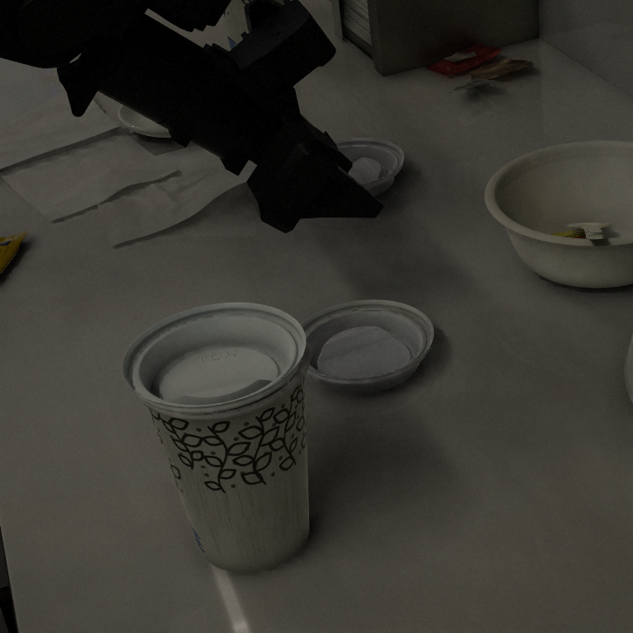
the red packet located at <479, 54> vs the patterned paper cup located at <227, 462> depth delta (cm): 60
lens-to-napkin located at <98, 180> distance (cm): 111
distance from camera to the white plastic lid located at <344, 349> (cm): 83
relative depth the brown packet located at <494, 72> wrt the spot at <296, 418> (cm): 56
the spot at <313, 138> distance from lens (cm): 78
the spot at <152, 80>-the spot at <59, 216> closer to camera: spot at <152, 80>
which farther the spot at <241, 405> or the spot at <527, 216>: spot at <527, 216>
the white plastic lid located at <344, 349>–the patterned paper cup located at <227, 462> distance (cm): 22
